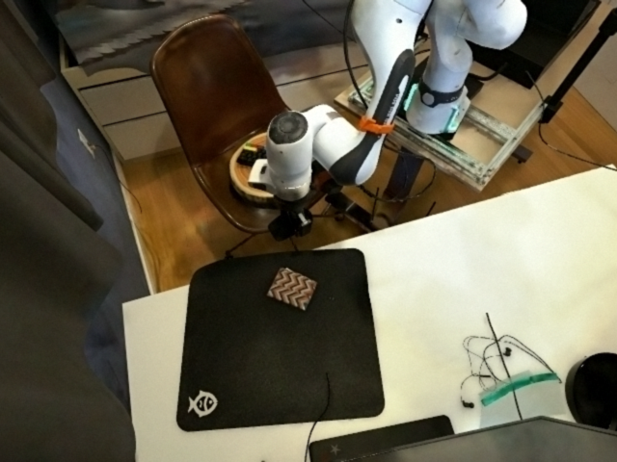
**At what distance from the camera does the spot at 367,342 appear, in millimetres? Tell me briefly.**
From the lens, the spot at 367,342 is about 881mm away.

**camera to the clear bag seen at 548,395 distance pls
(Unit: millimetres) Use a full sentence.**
Relative to the camera, the clear bag seen at 548,395 sits at a depth of 826mm.

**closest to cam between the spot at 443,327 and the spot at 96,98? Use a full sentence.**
Between the spot at 443,327 and the spot at 96,98, the one closer to the camera is the spot at 443,327.

